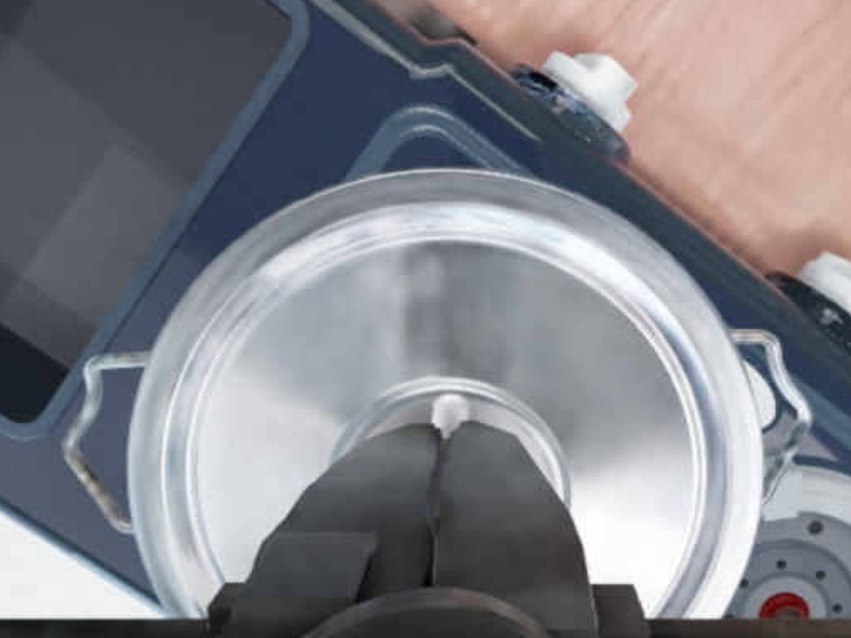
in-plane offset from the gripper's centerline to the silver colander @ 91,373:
left: 2.7 inches and up: 0.5 inches
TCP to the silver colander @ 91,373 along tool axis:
1.2 inches
